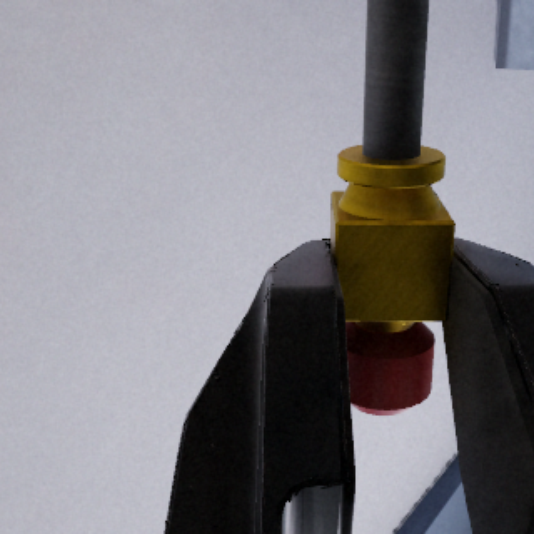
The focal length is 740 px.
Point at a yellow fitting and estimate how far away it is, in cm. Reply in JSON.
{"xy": [396, 177], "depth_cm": 9.1}
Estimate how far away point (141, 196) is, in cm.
93.1
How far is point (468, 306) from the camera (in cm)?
8.6
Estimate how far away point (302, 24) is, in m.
1.140
